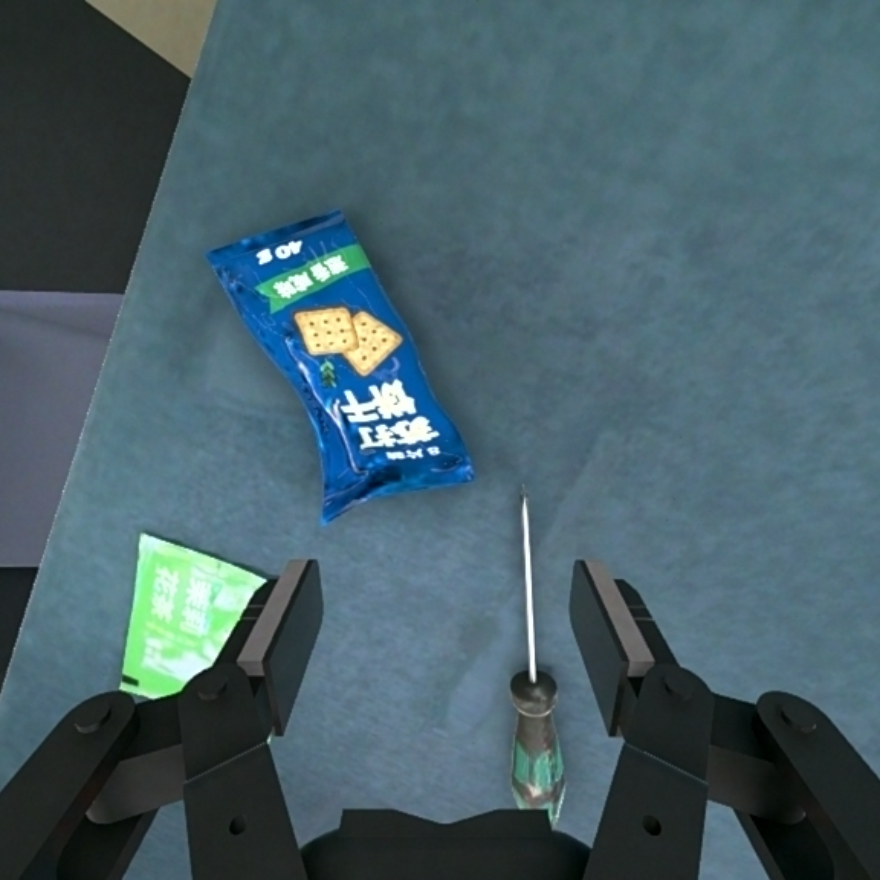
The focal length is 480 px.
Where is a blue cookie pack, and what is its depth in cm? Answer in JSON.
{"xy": [318, 330], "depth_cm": 17.4}
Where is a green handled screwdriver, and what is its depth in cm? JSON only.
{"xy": [532, 770], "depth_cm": 22.7}
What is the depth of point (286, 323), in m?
0.175
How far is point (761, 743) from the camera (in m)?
0.084
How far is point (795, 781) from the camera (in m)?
0.076
